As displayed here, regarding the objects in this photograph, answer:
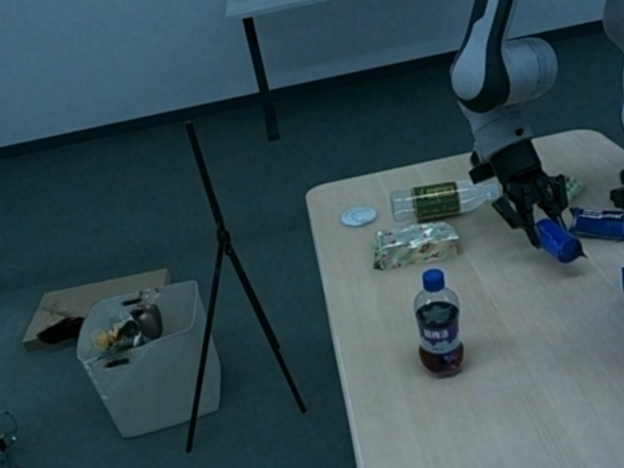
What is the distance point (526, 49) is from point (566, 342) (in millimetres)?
441

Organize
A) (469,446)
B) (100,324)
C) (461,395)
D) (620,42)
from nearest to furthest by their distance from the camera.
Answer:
1. (469,446)
2. (461,395)
3. (620,42)
4. (100,324)

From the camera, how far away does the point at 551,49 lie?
1.001 metres

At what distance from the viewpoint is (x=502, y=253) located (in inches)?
44.71

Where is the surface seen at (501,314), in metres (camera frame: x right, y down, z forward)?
(0.295, 0.125, 0.993)

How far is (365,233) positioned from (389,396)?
1.513ft

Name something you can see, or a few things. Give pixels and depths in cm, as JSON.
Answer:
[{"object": "clear water bottle", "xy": [416, 198], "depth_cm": 125.8}, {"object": "dark drink bottle", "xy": [444, 308], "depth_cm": 84.3}]

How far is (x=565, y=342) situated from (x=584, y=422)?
15.2 centimetres

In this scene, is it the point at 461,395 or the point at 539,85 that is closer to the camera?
the point at 461,395

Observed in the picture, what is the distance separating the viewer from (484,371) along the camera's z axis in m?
0.893

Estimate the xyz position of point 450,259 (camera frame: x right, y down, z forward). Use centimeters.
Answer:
(24.8, 4.6, 115.1)

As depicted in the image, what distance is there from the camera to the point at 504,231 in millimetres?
1196

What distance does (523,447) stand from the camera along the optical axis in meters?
0.769

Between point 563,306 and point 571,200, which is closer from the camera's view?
point 563,306

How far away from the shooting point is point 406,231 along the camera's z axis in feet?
3.905

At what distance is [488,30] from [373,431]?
0.583 m

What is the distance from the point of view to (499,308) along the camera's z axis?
1.006m

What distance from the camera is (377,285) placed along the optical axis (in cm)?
112.5
